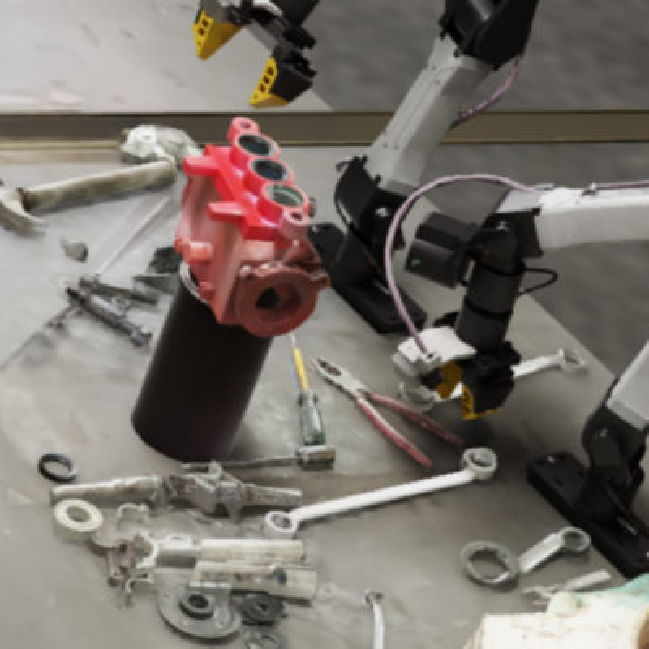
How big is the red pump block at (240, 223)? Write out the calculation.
Real span ≈ 21.0 cm
Endpoints: (194, 155), (305, 321)
Apparent span = √((305 - 194)² + (321 - 155)²) = 200 px
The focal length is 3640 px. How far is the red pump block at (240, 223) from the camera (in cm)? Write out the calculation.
Depth = focal length · real span / apparent span = 3640 · 21.0 / 200 = 382.2 cm
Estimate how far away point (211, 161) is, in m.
3.852
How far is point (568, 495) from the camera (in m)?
4.102
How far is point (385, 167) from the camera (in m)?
4.239
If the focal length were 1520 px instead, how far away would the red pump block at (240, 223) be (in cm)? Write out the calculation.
Depth = focal length · real span / apparent span = 1520 · 21.0 / 200 = 159.6 cm
